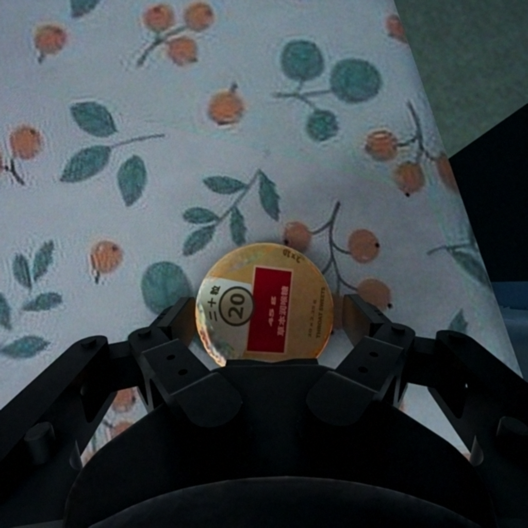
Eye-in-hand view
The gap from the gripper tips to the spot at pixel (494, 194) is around 24.6 centimeters.
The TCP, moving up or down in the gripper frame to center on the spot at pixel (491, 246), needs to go 1.6 centimeters up.
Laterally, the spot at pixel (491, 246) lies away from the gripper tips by 22.7 centimeters right.
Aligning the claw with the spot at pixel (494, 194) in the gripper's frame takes 21.2 centimeters right and 6.7 centimeters up.
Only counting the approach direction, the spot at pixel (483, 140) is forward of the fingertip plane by 11.2 centimeters.
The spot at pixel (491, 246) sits 25.4 centimeters from the camera.
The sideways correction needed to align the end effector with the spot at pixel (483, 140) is 19.7 centimeters right.
